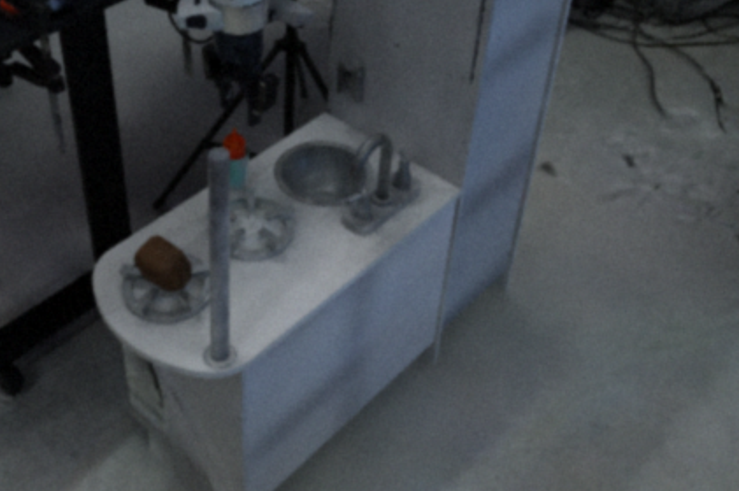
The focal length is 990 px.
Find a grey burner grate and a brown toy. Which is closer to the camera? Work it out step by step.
Grey burner grate: at (248, 225), depth ~ 153.4 cm
Brown toy: at (157, 269), depth ~ 135.9 cm
Depths: 135.9 < 153.4
Closer: brown toy
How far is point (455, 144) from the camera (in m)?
1.593
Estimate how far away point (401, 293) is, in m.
1.648
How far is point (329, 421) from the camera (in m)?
1.660
